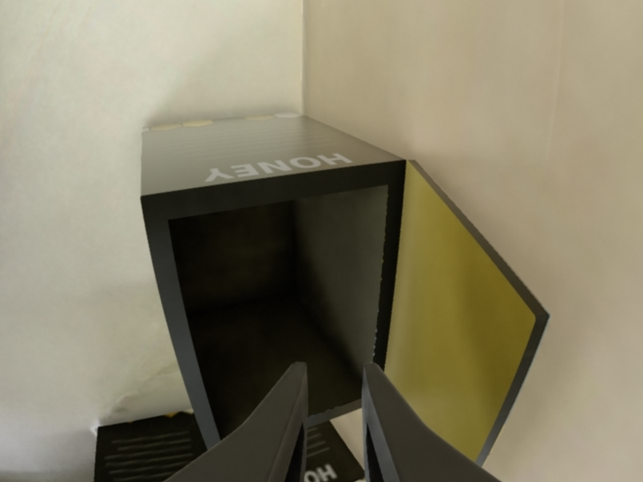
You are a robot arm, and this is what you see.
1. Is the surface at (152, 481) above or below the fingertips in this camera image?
Below
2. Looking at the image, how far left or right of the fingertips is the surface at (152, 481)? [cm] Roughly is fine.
14 cm to the left
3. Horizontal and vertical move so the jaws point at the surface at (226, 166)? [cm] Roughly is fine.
4 cm to the left; 4 cm up
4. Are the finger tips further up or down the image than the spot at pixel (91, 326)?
Down
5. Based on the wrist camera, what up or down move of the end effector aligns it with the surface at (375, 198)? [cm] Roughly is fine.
2 cm up
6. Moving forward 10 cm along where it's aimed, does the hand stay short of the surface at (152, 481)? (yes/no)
No
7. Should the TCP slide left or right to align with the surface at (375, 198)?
Right
